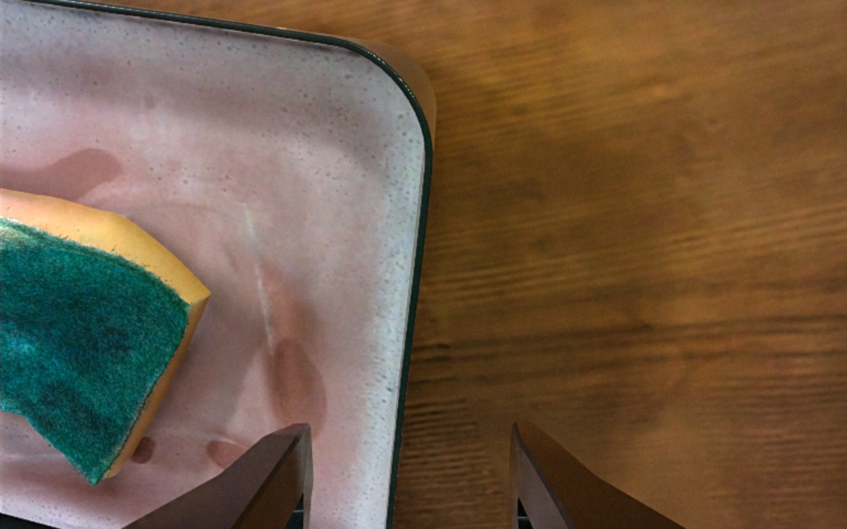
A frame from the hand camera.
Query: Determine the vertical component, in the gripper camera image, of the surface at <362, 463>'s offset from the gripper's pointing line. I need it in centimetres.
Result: 5.8 cm down.
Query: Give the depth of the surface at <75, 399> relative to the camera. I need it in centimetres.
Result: About 24.3 cm.
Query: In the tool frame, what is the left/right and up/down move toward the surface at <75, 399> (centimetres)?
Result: 9.4 cm to the left, 3.6 cm down.
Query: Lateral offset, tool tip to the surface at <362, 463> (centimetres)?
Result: 1.5 cm to the left.
